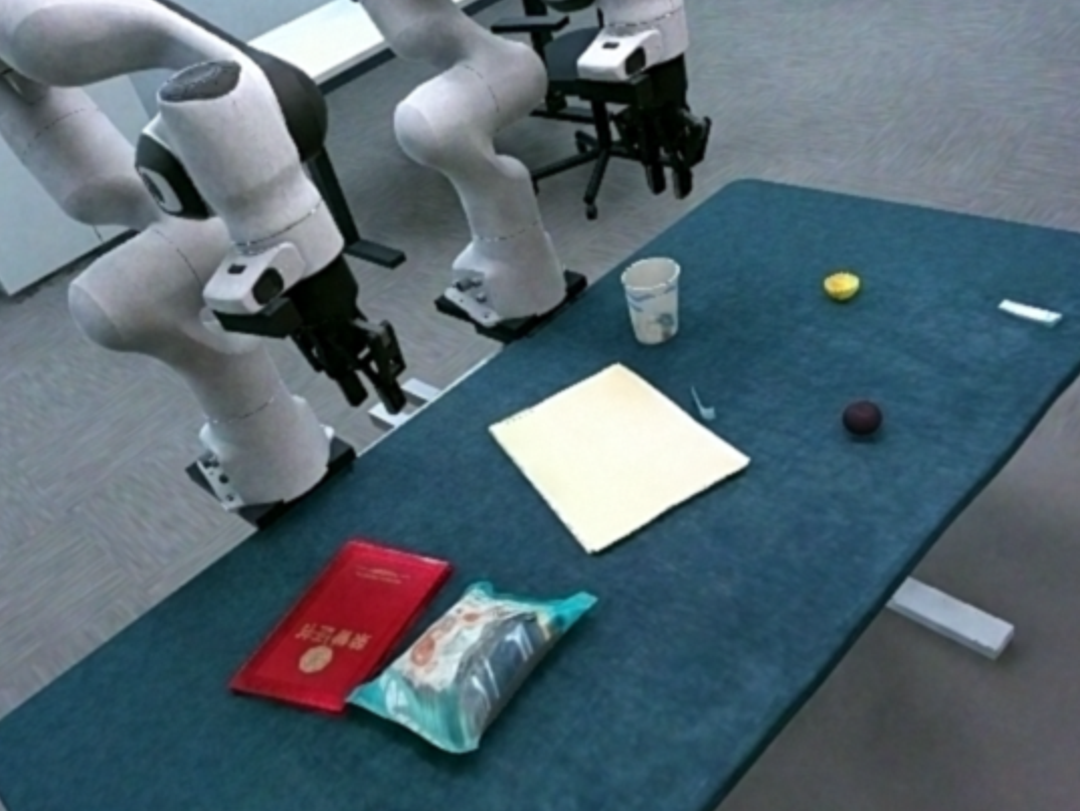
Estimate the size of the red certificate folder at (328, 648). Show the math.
Physical size: about 22.6 cm
Edges: (285, 700), (407, 553)
Size in pixels = sqrt((407 - 285)^2 + (700 - 553)^2) = 191 px
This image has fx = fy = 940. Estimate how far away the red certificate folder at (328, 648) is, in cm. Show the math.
Distance from the camera = focal length * physical size / size in pixels = 940 * 22.6 / 191 = 111.2 cm
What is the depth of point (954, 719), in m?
1.632
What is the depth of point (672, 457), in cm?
119.1
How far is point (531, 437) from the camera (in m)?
1.292
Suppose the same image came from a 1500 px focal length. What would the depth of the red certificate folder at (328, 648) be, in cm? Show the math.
Distance from the camera = focal length * physical size / size in pixels = 1500 * 22.6 / 191 = 177.5 cm
